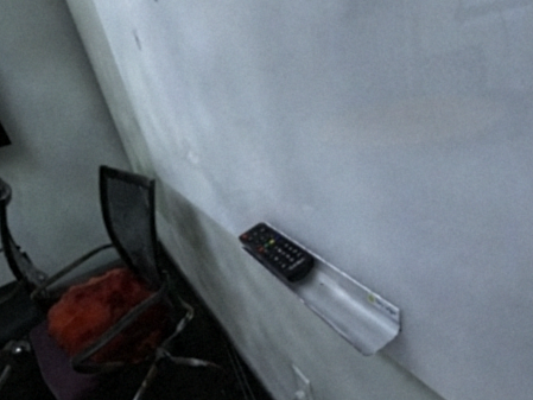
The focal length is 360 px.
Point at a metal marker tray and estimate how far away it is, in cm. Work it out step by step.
Position in the image: (354, 313)
Edge pixels: (306, 305), (337, 269)
Apparent span = √((337 - 306)² + (305 - 269)²) = 48 px
Actual span ≈ 6.3 cm
Distance from the camera = focal length × actual span / apparent span = 360 × 6.3 / 48 = 47.2 cm
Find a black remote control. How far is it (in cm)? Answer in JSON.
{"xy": [285, 252], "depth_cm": 55.2}
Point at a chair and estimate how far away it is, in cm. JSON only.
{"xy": [6, 322], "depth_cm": 143.0}
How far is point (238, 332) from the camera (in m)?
1.441
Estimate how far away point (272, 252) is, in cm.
56.5
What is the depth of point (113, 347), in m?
1.094
